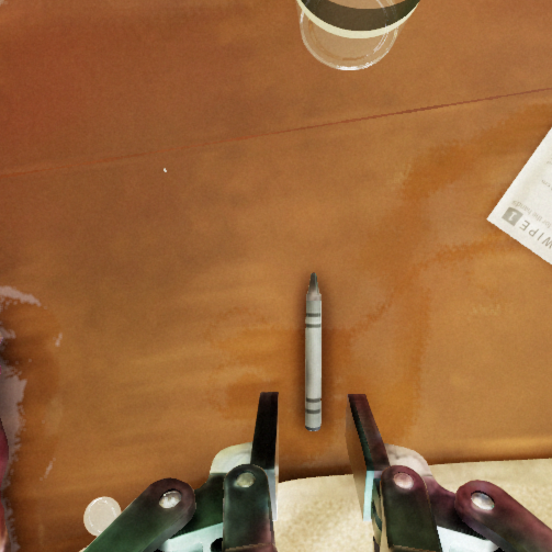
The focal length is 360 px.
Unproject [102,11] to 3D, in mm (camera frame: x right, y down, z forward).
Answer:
(-102, -156, 223)

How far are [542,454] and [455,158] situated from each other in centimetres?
16.5

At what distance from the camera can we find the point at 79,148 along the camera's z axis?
0.213 meters

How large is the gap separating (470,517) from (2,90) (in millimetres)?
296

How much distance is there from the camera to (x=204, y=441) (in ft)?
0.623

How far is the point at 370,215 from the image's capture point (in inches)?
7.90

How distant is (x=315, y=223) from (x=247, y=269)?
0.046 metres

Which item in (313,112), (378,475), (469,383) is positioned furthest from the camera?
(313,112)

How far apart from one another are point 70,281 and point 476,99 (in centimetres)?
25.0

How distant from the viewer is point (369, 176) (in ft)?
0.668

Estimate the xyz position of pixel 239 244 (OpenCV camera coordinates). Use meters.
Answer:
(-0.020, -0.017, 0.202)

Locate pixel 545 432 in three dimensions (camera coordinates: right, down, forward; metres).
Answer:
(0.141, 0.082, 0.183)

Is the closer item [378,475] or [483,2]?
[378,475]

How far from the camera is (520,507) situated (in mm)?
85

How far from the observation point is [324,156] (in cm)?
20.6

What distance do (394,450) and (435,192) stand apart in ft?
0.474

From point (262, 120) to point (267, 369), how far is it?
140mm

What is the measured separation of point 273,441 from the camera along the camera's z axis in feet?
0.367

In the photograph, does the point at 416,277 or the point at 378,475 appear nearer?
the point at 378,475

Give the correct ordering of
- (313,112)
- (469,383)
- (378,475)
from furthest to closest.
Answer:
(313,112) > (469,383) > (378,475)

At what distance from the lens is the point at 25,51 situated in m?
0.222

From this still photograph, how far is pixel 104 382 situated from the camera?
196 mm

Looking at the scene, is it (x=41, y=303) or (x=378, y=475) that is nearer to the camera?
(x=378, y=475)
